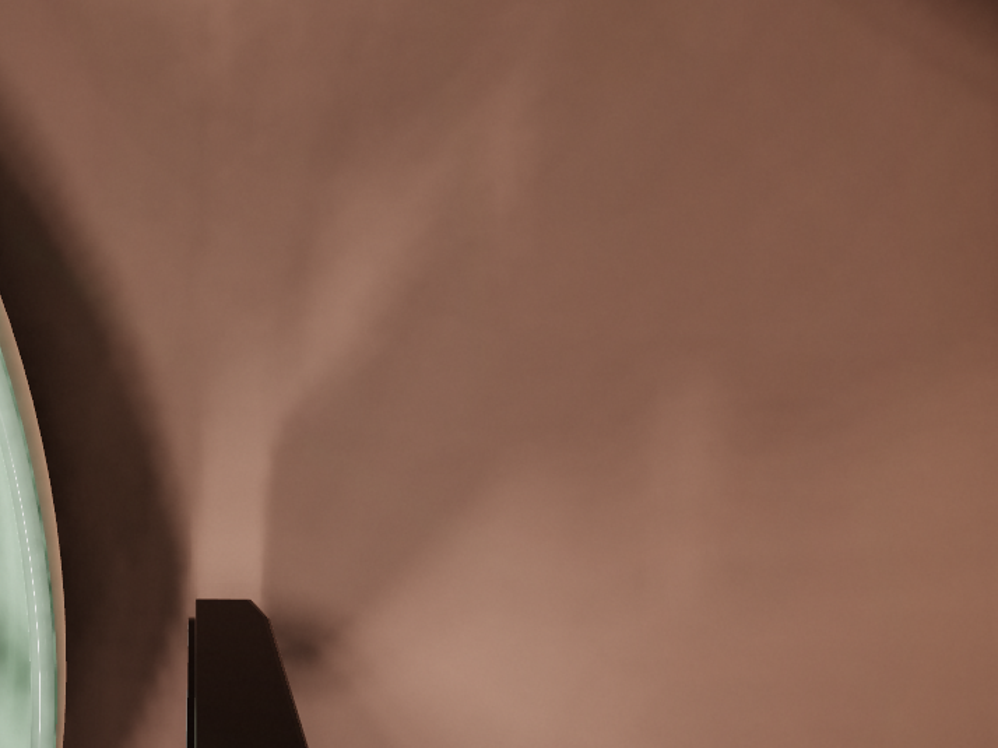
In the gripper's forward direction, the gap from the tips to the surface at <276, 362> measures 1.3 centimetres.
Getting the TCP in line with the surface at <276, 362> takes 2.0 centimetres right and 3.0 centimetres up.
